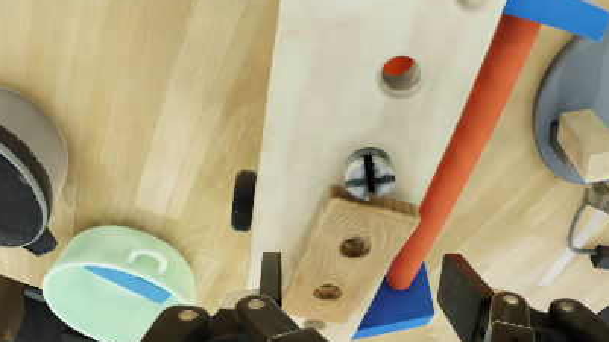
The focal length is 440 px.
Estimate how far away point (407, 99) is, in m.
0.14
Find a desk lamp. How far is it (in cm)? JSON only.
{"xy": [588, 85], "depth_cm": 23.8}
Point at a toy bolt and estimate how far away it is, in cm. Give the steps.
Pixel: (359, 167)
Edges: (345, 177), (394, 169)
Size in pixels = √((394 − 345)² + (177 − 169)²) = 50 px
True size ≈ 1.9 cm
Depth = focal length × true size ÷ size in pixels = 440 × 1.9 ÷ 50 = 16.7 cm
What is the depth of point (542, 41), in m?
0.23
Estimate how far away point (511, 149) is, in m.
0.30
